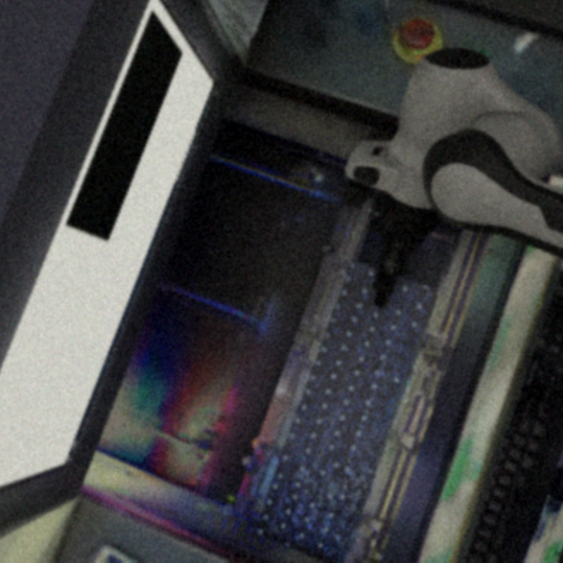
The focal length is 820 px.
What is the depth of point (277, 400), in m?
1.08
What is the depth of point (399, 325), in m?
1.07
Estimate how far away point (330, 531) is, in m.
1.04
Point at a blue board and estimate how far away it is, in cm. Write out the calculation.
Location: (320, 507)
Edge pixels: (303, 397), (389, 429)
Apparent size = √((389 - 303)² + (429 - 397)²) = 92 px
Actual size ≈ 11.8 cm
Distance from the camera = focal length · actual size / apparent size = 820 · 11.8 / 92 = 105.2 cm
